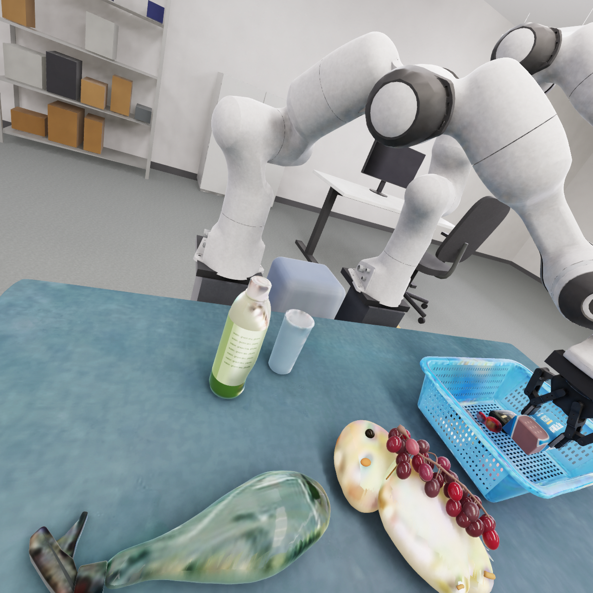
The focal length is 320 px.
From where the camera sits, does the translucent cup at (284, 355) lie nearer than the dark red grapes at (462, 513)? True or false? false
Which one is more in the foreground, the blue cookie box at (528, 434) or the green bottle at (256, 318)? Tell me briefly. The green bottle.
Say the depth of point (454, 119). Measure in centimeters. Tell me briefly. It's about 45.5 cm away.
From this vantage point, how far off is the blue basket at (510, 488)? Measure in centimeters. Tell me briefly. 47.2 cm or so.
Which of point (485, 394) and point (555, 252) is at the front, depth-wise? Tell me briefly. Looks like point (555, 252).
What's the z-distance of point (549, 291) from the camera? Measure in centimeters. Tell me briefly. Maybe 54.0 cm.
